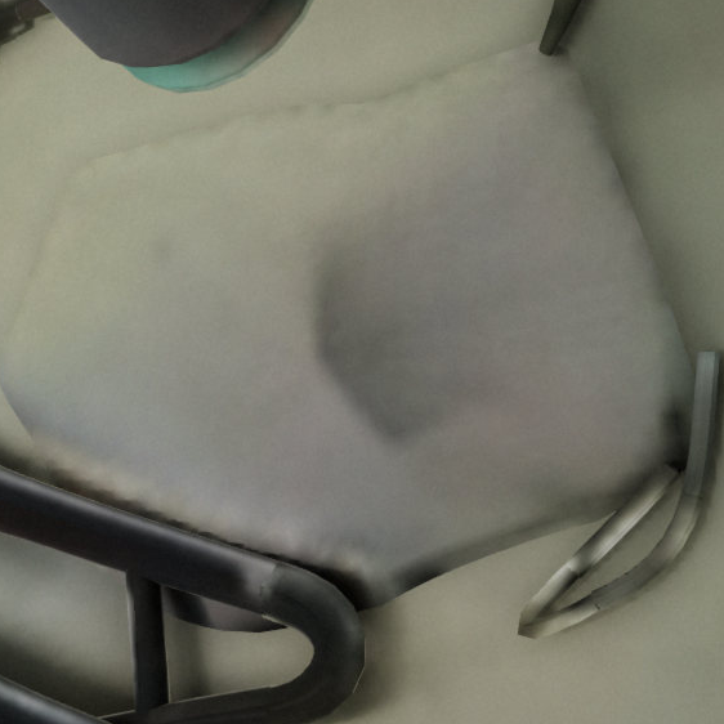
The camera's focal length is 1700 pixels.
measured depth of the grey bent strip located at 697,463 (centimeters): 38
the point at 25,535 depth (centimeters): 46
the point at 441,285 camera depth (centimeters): 41
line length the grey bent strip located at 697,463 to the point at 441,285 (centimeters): 8
